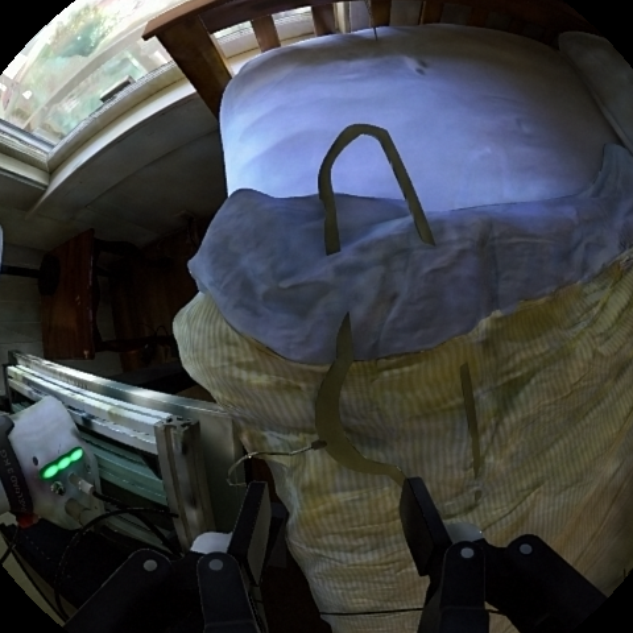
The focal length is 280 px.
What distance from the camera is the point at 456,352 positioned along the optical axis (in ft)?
0.661

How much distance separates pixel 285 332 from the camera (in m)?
0.191

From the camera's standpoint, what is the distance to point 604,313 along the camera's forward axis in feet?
0.650

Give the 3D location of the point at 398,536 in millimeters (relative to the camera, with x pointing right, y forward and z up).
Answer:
(98, 247, -262)

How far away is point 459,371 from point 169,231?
1.305 meters

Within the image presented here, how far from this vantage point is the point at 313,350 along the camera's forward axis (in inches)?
7.44

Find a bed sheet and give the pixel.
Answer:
(439, 286)

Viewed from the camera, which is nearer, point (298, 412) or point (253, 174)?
point (298, 412)

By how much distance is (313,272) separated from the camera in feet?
0.584

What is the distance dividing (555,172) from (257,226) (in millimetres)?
417

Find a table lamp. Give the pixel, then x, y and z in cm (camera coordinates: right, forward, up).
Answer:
(48,277), at (-94.3, 63.9, 13.9)

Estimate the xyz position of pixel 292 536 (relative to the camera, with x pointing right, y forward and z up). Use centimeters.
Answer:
(-3.1, 26.5, -27.1)

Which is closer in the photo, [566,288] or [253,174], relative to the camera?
[566,288]

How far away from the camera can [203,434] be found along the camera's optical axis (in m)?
0.270

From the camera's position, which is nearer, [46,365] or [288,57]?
[288,57]

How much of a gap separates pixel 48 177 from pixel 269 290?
917 mm

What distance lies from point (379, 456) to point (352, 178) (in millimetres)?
289

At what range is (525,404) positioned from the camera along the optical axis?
0.726ft

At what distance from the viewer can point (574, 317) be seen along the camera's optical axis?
0.201 meters

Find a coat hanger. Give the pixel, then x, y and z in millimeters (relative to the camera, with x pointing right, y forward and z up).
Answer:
(330, 397), at (10, 201, -61)

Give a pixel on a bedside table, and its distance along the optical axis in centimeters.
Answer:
(77, 264), 65.2 centimeters
